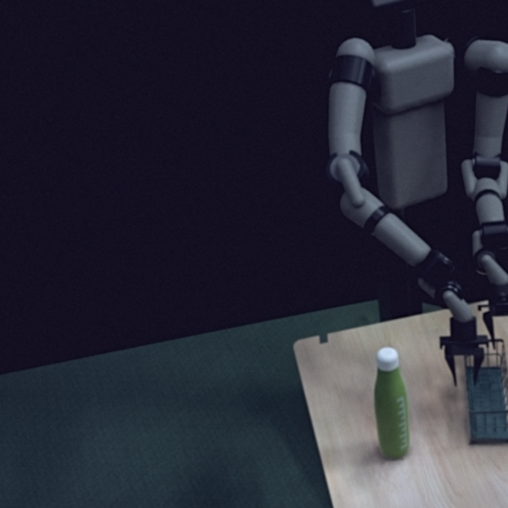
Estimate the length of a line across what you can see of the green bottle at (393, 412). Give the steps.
True span ≈ 7.0 cm
Edge pixels: (374, 414), (408, 411)
Span in pixels = √((408 - 374)² + (414 - 411)²) = 34 px
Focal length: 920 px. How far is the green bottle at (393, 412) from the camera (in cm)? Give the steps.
Depth = focal length · true span / span in pixels = 920 · 7.0 / 34 = 189.4 cm
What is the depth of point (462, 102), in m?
3.00
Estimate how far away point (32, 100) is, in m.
2.83
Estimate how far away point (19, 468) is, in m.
2.98
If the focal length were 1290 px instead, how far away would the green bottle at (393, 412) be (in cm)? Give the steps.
Depth = focal length · true span / span in pixels = 1290 · 7.0 / 34 = 265.6 cm
